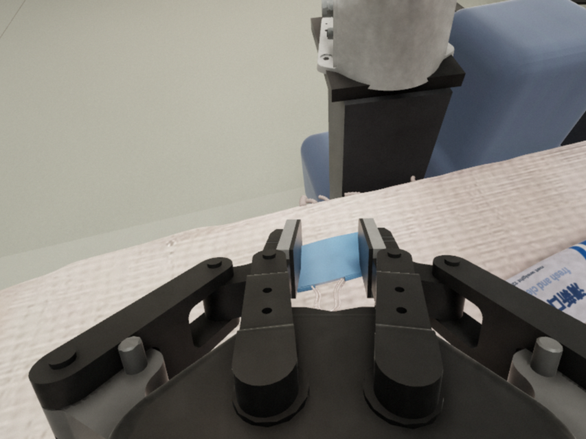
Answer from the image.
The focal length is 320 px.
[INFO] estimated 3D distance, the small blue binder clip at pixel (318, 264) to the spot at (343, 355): 3 inches.
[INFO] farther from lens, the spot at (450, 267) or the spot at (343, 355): The spot at (450, 267).
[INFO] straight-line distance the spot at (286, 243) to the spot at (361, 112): 13 inches.
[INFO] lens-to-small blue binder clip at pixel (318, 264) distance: 6 inches.
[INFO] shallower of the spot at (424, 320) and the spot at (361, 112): The spot at (424, 320).
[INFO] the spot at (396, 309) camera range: 3 inches.
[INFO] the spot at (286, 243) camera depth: 5 inches.
